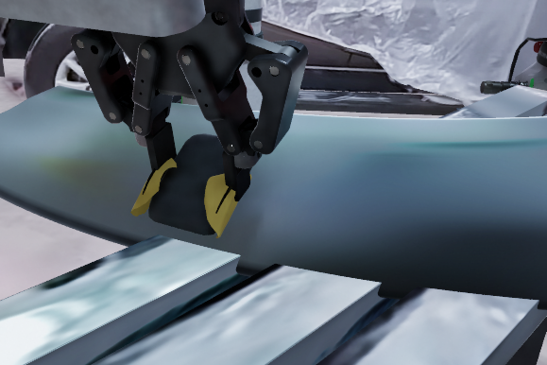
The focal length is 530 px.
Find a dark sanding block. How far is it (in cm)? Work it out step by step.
Pixel: (200, 183)
Opposite edges: (159, 167), (236, 206)
Apparent size = √((236 - 159)² + (206 - 167)²) = 86 px
Physical size ≈ 5.6 cm
Depth = focal length × physical size / apparent size = 530 × 5.6 / 86 = 34.5 cm
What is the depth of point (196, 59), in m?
0.279
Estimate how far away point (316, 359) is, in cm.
27.8
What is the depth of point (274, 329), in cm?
26.6
